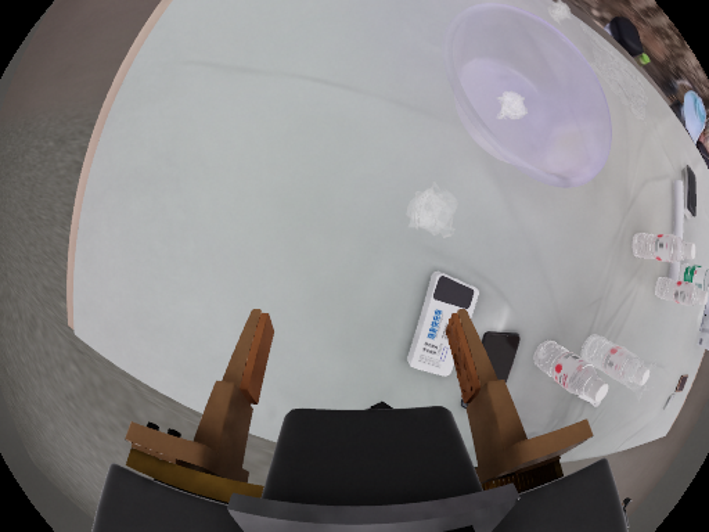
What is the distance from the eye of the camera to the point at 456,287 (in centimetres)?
39.3

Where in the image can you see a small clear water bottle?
(544, 358)

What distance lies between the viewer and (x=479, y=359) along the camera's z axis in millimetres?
85

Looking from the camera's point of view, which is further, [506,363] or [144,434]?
[506,363]

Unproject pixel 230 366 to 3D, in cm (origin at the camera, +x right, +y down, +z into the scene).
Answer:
(-4.2, 3.4, 8.3)

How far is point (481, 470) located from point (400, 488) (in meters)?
0.073

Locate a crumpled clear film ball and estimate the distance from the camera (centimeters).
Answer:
(431, 215), 35.7 centimeters

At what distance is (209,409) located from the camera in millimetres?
66

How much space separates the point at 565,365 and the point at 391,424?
487mm

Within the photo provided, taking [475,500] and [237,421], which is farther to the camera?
[237,421]

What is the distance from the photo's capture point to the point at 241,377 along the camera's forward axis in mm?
80

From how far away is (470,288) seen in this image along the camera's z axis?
394 mm

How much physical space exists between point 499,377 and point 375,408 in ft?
1.663

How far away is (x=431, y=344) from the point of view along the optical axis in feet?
1.326

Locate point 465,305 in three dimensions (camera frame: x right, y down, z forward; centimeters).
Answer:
(17.1, 6.0, 39.7)

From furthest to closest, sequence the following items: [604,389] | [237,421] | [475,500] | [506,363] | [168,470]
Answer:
1. [506,363]
2. [604,389]
3. [237,421]
4. [168,470]
5. [475,500]

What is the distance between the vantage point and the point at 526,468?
5.5cm

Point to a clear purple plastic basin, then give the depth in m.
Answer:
[506,47], 0.327 m

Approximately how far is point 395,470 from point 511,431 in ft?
0.198

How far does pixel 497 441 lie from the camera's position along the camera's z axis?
60 mm
